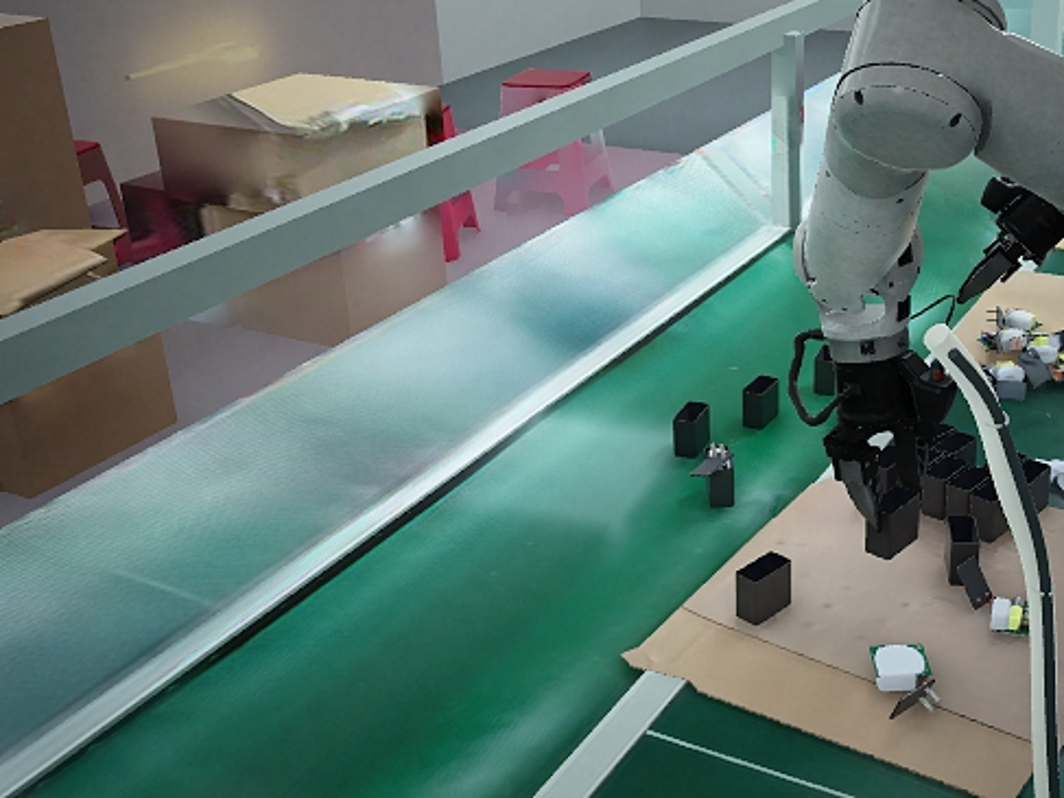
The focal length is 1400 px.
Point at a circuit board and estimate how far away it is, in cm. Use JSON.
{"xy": [905, 663], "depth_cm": 125.6}
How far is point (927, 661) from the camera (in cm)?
126.2
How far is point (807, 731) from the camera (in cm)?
120.5
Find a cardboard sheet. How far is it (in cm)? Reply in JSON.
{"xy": [840, 713], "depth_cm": 122.5}
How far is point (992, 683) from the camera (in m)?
1.256
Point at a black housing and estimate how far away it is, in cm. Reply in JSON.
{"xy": [901, 499], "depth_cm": 135.4}
